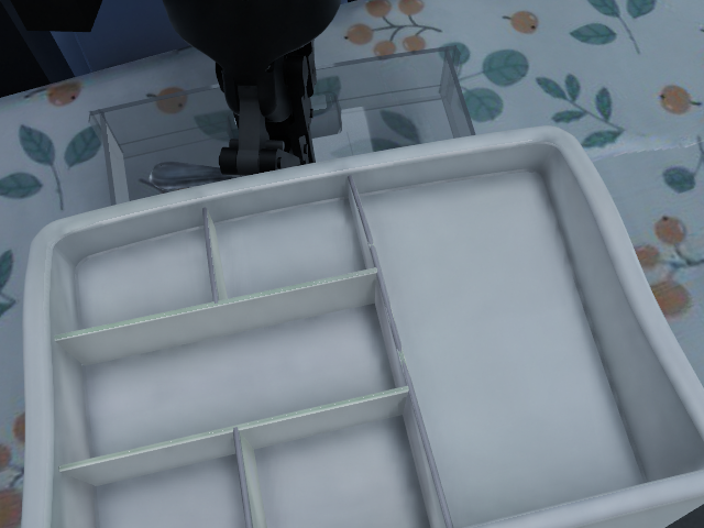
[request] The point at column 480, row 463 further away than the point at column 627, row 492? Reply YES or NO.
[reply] YES
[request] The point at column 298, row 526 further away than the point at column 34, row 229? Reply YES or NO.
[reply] NO
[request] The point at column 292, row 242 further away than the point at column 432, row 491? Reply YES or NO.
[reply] YES
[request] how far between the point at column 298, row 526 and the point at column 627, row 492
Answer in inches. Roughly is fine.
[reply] The distance is about 5 inches.
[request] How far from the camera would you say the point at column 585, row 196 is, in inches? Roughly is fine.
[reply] It's roughly 11 inches from the lens.
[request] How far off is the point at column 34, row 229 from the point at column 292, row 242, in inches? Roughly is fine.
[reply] About 11 inches.
